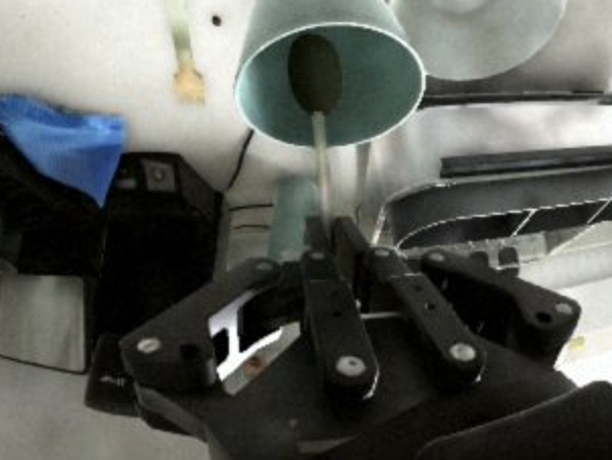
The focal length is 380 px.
[request] How far from the camera would you say the cutlery caddy located at (465,209) is? Tell me briefly.
[reply] About 10.2 inches from the camera.
[request] What's the distance to the spot at pixel (311,187) from the camera position? Tell me briefly.
[reply] It's 20.2 inches away.
[request] Compared with the spot at pixel (104,280), is the spot at pixel (365,396) farther from the camera? Answer yes or no.
[reply] no
[request] How long would a straight line from the spot at pixel (311,187) to the cutlery caddy located at (465,209) be? Tell me briefly.
[reply] Straight line: 11.0 inches.
[request] distance camera the spot at pixel (517,152)
Tell me briefly.
[reply] That's 10.3 inches.
[request] Okay, the spot at pixel (392,294) versus the spot at pixel (420,398): which one's closer to the camera? Tell me briefly.
[reply] The spot at pixel (420,398) is nearer.
[request] Tell me how far it is between the spot at pixel (365,396) and the spot at pixel (343,191). Tell me briefly.
[reply] Straight line: 19.7 inches.
